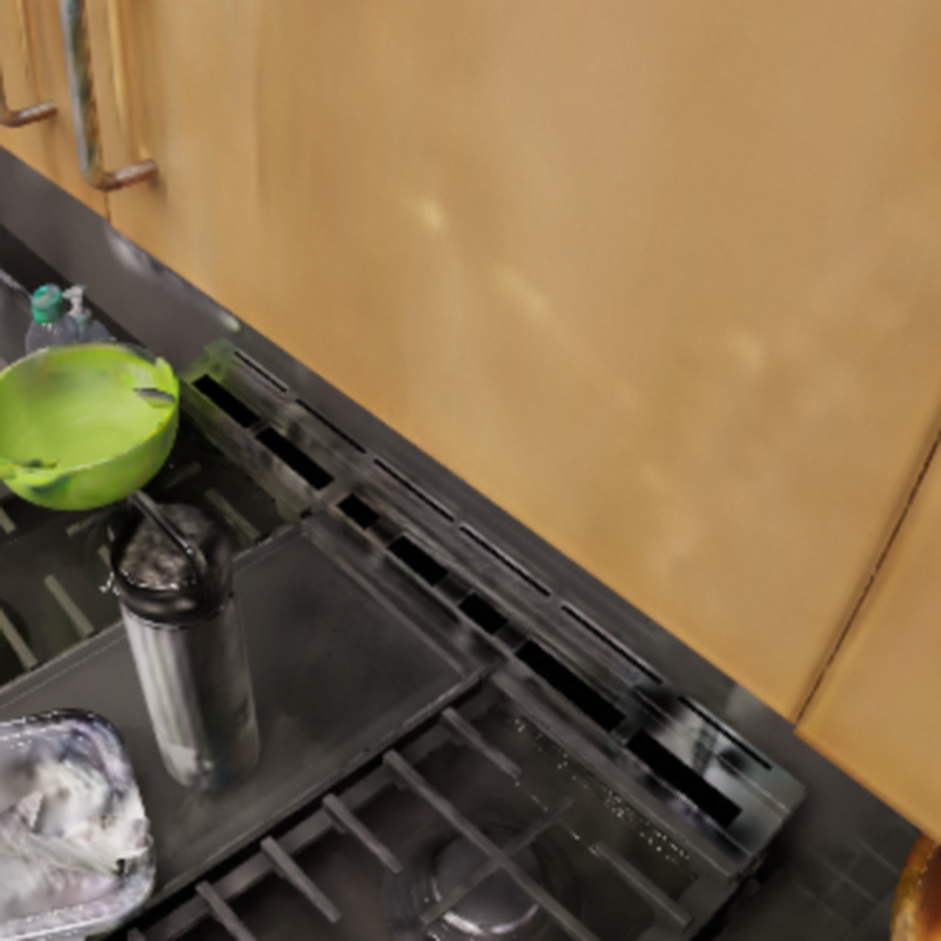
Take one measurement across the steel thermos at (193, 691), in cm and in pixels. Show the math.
Real size ≈ 7.4 cm
Opposite edges: (144, 700), (252, 681)
Apparent size = √((252 - 144)² + (700 - 681)²) = 110 px
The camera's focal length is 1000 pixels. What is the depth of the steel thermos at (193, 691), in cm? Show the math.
Depth = focal length · real size / apparent size = 1000 · 7.4 / 110 = 67.3 cm
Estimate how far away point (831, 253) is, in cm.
20.1
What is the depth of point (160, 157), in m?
0.41
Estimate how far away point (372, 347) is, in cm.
35.5
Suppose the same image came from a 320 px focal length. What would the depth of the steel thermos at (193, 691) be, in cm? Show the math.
Depth = focal length · real size / apparent size = 320 · 7.4 / 110 = 21.5 cm
